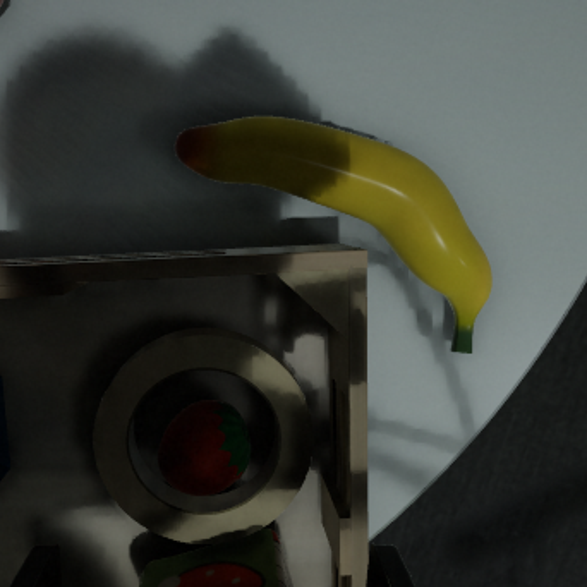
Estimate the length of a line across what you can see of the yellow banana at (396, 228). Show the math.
Real span ~ 14.4 cm
Opposite edges: (239, 118), (490, 293)
Span in pixels = sqrt((490 - 239)**2 + (293 - 118)**2) = 306 px
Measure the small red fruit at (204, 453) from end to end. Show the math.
Real span ~ 4.5 cm
Opposite edges: (204, 400), (204, 496)
Span in pixels = 496 - 400 = 96 px
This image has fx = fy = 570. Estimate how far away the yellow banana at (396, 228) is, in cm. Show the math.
Depth = focal length * real span / span in pixels = 570 * 14.4 / 306 = 26.8 cm
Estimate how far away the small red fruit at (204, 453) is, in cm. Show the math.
Depth = focal length * real span / span in pixels = 570 * 4.5 / 96 = 26.7 cm
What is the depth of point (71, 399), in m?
0.302
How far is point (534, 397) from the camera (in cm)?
108.8
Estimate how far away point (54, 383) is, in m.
0.300
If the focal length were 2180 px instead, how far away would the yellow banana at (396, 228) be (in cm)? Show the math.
Depth = focal length * real span / span in pixels = 2180 * 14.4 / 306 = 102.6 cm
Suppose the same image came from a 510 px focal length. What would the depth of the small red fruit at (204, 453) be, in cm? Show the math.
Depth = focal length * real span / span in pixels = 510 * 4.5 / 96 = 23.9 cm
